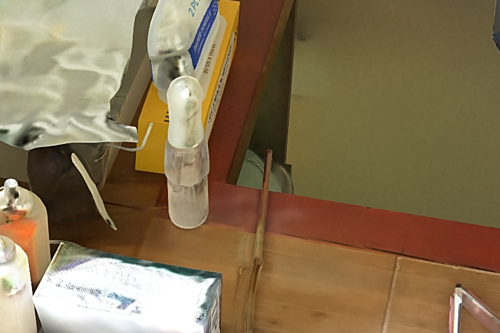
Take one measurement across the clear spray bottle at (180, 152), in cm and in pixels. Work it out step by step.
Physical size ~ 6.8 cm
Edges: (164, 152), (208, 152)
Apparent size = 208 - 164 = 44 px
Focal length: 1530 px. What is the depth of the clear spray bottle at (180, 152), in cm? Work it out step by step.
Depth = focal length * physical size / apparent size = 1530 * 6.8 / 44 = 236.5 cm
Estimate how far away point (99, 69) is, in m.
2.48
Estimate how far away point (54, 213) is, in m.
2.44
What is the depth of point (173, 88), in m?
2.30
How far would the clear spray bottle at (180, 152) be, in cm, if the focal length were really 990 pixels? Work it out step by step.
Depth = focal length * physical size / apparent size = 990 * 6.8 / 44 = 153.0 cm
